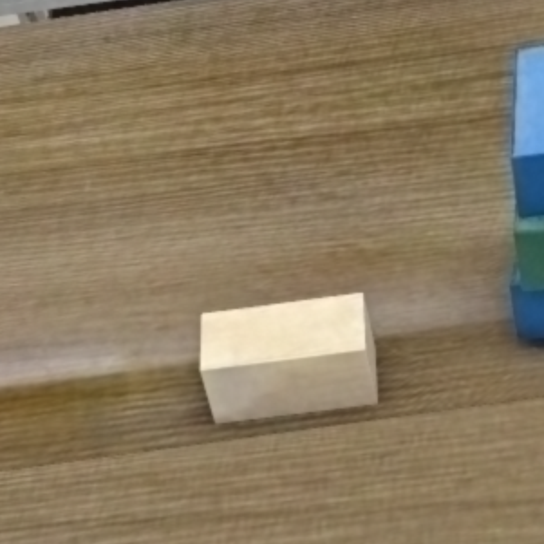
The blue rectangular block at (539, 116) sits 85.4 cm from the camera.
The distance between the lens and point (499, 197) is 96.2 cm.
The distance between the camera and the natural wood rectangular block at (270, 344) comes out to 88.6 cm.
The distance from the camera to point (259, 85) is 104.5 cm.
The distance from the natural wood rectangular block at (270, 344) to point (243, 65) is 20.7 cm.
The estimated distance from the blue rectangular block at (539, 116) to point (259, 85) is 21.7 cm.
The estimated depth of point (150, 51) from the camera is 107.9 cm.
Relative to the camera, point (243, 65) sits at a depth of 105.7 cm.
